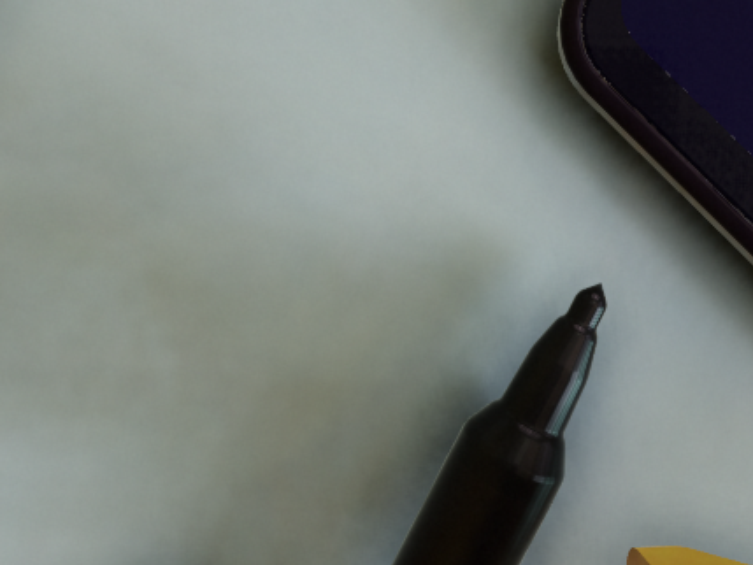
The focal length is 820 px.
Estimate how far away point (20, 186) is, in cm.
10.8
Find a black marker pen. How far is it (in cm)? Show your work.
Position in the image: (495, 448)
Edges: (437, 476), (538, 528)
Size in the image = sqrt((538 - 437)^2 + (528 - 476)^2) = 114 px
Physical size ≈ 1.2 cm
Depth = focal length * physical size / size in the image = 820 * 1.2 / 114 = 8.6 cm
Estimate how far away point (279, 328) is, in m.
0.105
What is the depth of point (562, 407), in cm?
8.8
